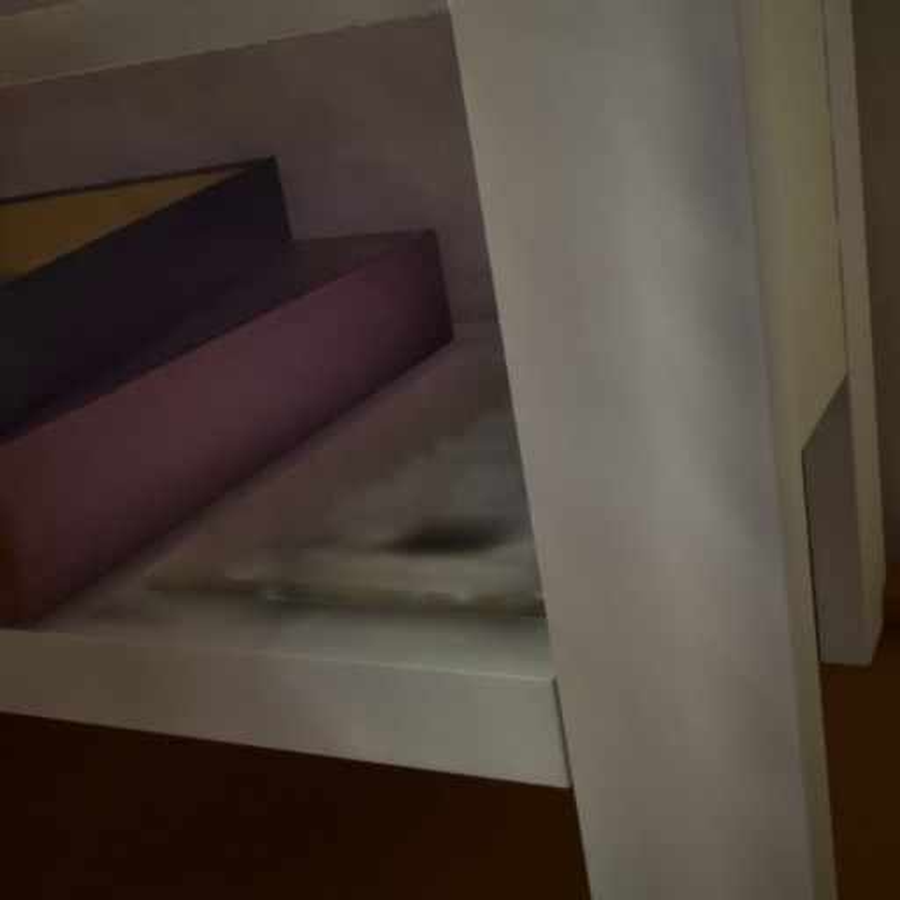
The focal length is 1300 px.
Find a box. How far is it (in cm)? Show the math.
Location: (192, 371)
Opposite edges: (155, 332), (252, 476)
Size in pixels = √((252 - 155)² + (476 - 332)²) = 174 px
True size ≈ 6.2 cm
Depth = focal length × true size / size in pixels = 1300 × 6.2 / 174 = 46.3 cm
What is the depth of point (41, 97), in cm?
69.7
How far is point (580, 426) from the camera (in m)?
0.264
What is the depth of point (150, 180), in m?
0.625
